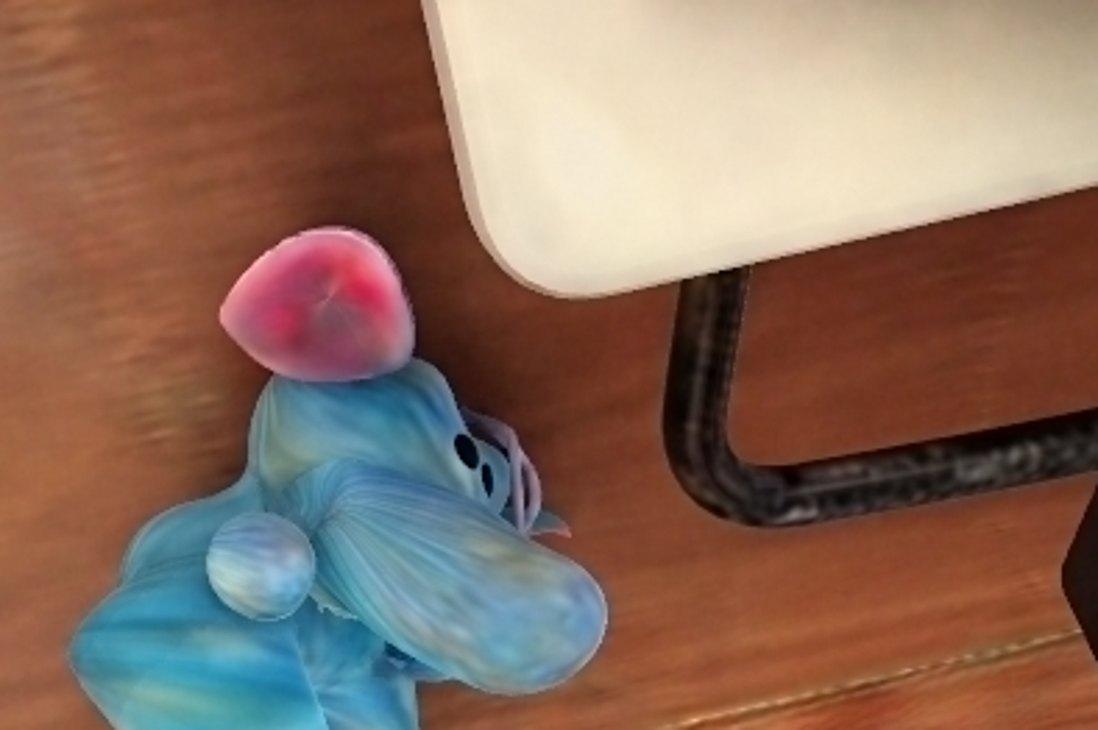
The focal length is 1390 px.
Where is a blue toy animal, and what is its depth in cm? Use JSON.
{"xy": [355, 555], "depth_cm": 17.9}
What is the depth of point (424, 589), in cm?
17.6
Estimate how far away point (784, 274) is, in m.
0.213
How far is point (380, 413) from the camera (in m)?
0.187
